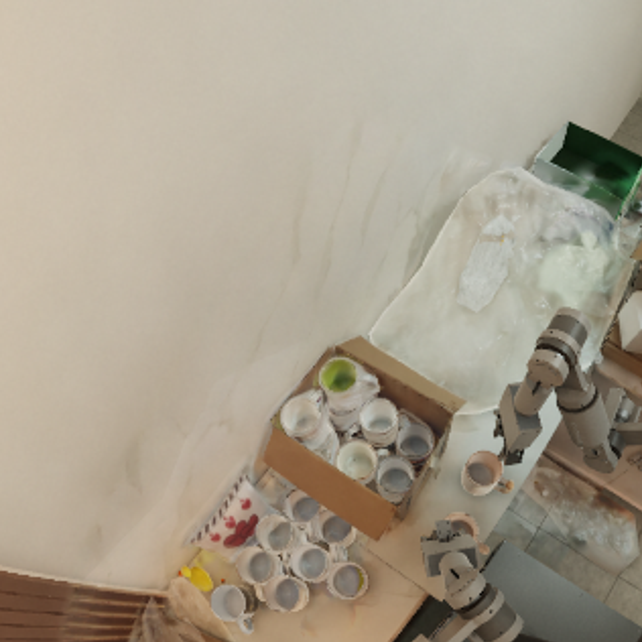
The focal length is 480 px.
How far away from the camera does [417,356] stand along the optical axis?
1125 mm

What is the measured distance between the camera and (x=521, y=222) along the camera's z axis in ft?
3.635

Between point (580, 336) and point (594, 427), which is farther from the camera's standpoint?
point (594, 427)

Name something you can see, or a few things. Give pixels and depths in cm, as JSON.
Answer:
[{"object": "heart print white pillow", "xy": [236, 533], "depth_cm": 92.1}, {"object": "bubble wrap", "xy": [590, 531], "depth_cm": 151.2}]

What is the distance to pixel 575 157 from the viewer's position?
1.556 metres

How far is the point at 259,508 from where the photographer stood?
0.953 m

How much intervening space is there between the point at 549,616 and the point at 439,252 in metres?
1.080

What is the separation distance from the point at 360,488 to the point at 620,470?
3.673 feet

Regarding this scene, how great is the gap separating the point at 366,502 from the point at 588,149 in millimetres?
1504

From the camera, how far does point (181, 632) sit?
841 millimetres

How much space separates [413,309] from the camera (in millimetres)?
1157

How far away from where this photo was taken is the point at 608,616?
1024 mm

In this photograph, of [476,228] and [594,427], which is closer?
[594,427]

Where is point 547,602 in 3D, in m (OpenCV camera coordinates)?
(0.644, 0.812, 1.094)

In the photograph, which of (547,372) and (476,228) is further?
(476,228)

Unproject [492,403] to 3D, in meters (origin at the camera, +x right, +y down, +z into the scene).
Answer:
(0.412, 0.195, 1.078)

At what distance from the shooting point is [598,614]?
3.397 feet

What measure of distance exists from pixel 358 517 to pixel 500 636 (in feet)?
1.367
